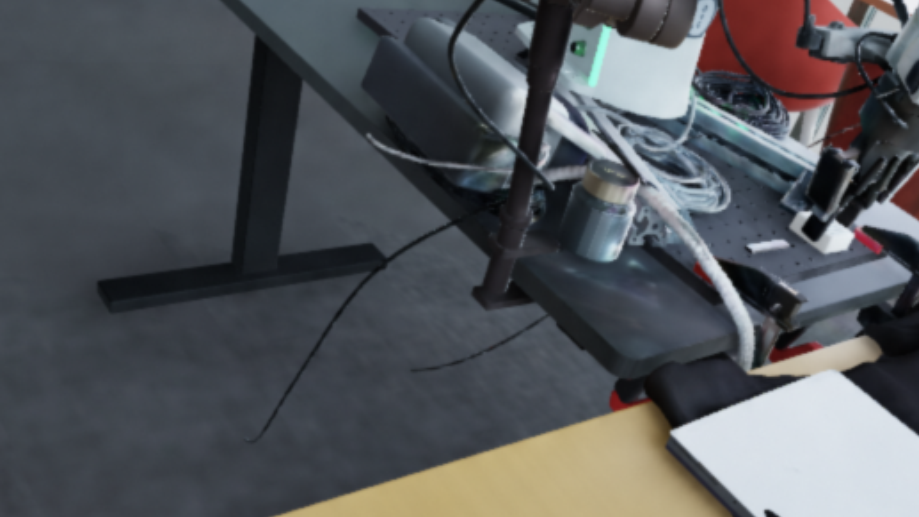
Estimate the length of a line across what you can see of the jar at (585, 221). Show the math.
Actual size: about 5.7 cm
Edge pixels: (563, 213), (625, 236)
Size in pixels = sqrt((625 - 563)^2 + (236 - 213)^2) = 66 px
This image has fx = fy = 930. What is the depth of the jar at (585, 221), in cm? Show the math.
Distance = focal length * actual size / size in pixels = 930 * 5.7 / 66 = 80.3 cm
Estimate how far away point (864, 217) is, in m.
1.090
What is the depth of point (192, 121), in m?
2.349
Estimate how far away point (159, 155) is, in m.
2.173
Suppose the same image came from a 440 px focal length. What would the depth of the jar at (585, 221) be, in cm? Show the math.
Distance = focal length * actual size / size in pixels = 440 * 5.7 / 66 = 38.0 cm
